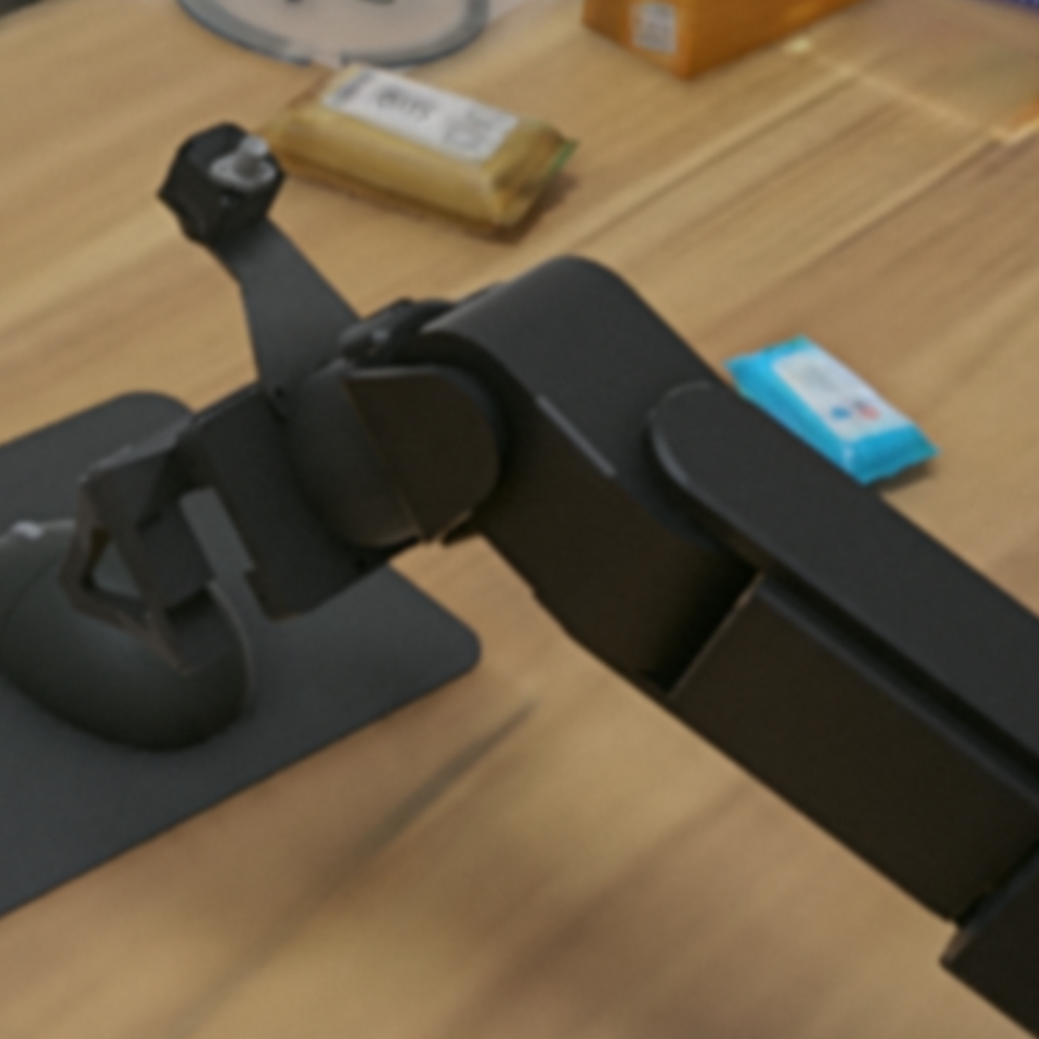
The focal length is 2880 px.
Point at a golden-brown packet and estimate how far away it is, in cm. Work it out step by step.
Pixel: (413, 146)
Edge pixels: (287, 104), (544, 186)
Size in pixels = sqrt((544 - 287)^2 + (186 - 104)^2) = 270 px
True size: about 12.0 cm
Distance from the camera = focal length * true size / size in pixels = 2880 * 12.0 / 270 = 128.0 cm
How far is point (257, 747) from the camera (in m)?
1.003
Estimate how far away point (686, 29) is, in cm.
137.7
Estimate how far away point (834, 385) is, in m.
1.178
